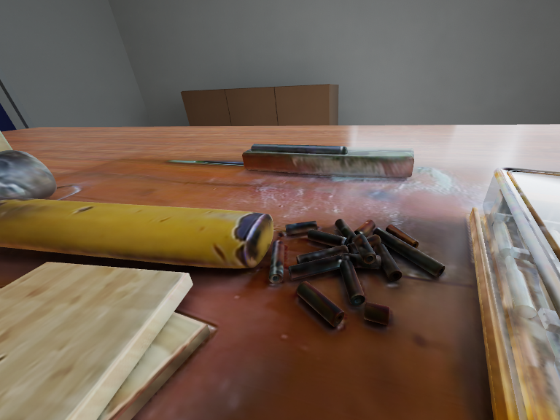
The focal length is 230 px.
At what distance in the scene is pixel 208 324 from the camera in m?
0.072

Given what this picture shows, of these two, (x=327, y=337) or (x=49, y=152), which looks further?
(x=49, y=152)

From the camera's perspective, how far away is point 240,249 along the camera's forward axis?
81 mm

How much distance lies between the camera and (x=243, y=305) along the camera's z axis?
7.5 cm

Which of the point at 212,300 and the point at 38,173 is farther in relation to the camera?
the point at 38,173

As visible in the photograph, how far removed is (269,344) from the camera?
0.205ft

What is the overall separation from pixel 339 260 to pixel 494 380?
49 mm

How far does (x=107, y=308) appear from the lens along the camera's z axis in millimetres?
69

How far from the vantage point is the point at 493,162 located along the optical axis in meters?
0.166

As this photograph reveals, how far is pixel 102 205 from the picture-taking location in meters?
0.111

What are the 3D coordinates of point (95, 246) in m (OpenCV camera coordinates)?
(-0.066, 0.013, 0.095)

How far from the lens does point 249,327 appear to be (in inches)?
2.69

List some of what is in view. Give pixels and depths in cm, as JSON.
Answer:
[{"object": "long narrow block", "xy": [329, 164], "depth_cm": 16.8}, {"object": "wooden block", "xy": [152, 377], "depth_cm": 5.6}]

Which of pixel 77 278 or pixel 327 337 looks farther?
pixel 77 278

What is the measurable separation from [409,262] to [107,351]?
9.2 cm

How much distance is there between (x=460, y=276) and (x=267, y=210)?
3.78 inches

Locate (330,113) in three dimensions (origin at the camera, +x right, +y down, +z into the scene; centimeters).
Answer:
(38.9, -70.0, 160.5)

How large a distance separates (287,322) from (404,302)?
3.7cm
